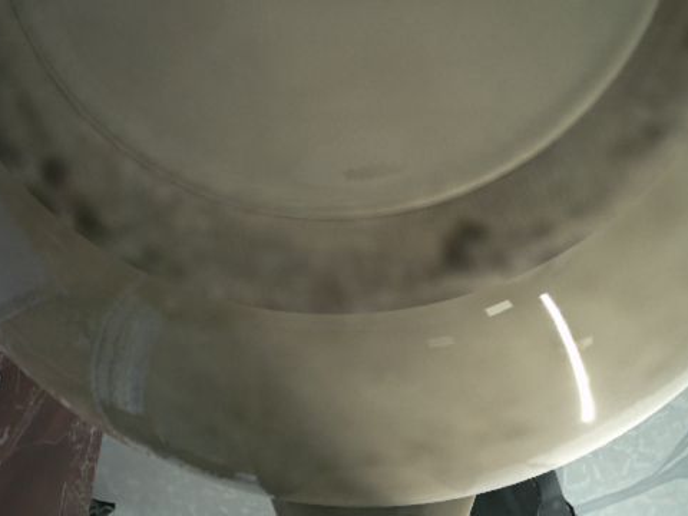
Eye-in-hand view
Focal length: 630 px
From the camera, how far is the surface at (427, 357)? That's 3.9 cm.
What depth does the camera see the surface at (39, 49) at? About 3.9 cm.
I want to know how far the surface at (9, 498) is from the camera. I'd say 50.1 cm.
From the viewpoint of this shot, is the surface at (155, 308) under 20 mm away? No
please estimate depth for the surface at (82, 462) 62.1 cm.
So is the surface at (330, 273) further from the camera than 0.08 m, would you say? No
